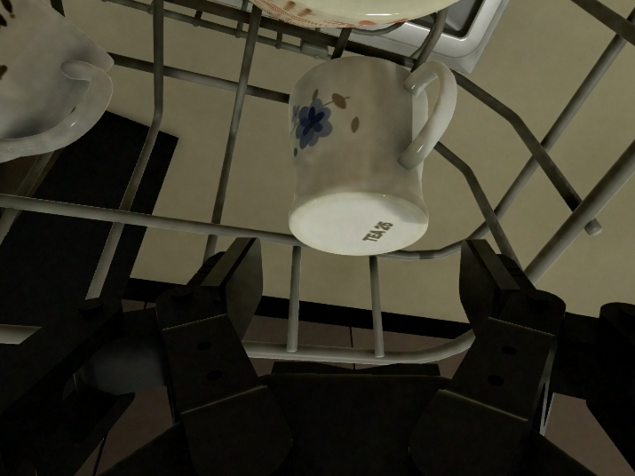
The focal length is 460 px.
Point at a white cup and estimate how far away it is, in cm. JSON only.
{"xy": [377, 131], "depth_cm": 17.1}
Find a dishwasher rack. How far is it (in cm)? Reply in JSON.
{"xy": [1, 335], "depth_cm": 14.7}
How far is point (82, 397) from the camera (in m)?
0.102
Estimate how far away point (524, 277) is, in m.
0.127
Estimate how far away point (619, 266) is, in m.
1.176
